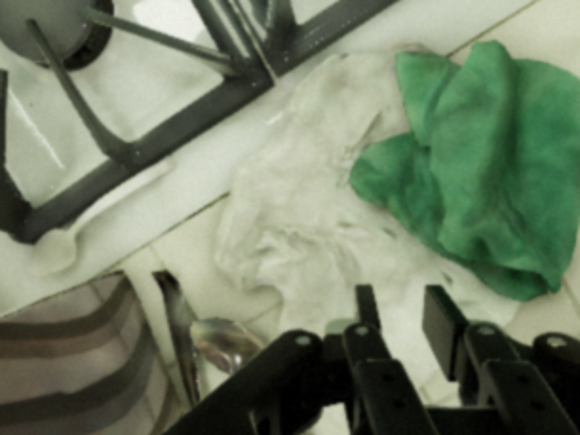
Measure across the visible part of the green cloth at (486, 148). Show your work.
Physical size ~ 12.3 cm
Edge pixels: (444, 258), (522, 59)
Size in pixels = sqrt((522 - 444)**2 + (258 - 59)**2) = 214 px
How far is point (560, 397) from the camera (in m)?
0.113
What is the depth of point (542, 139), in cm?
23.2
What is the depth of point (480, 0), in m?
0.234
